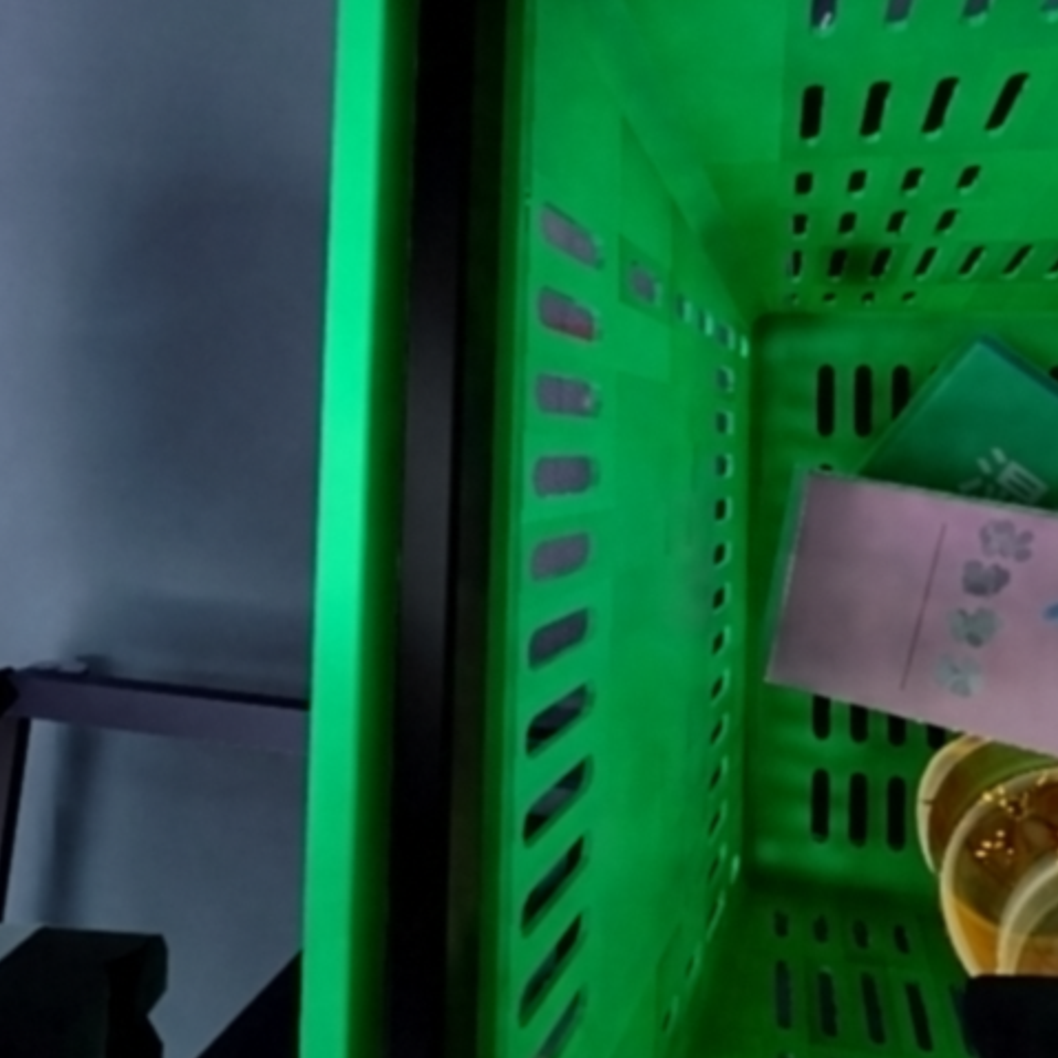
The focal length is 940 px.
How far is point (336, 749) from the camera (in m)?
0.113
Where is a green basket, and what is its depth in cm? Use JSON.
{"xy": [639, 69], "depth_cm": 17.0}
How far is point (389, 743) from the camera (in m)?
0.121
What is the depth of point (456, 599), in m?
0.114
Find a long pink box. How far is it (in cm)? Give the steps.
Location: (1001, 579)
Opposite edges: (1003, 741), (1052, 512)
Span in the image = √((1052 - 1003)² + (741 - 512)²) = 234 px
Real span ≈ 5.0 cm
Depth = focal length × real span / span in the image = 940 × 5.0 / 234 = 20.1 cm
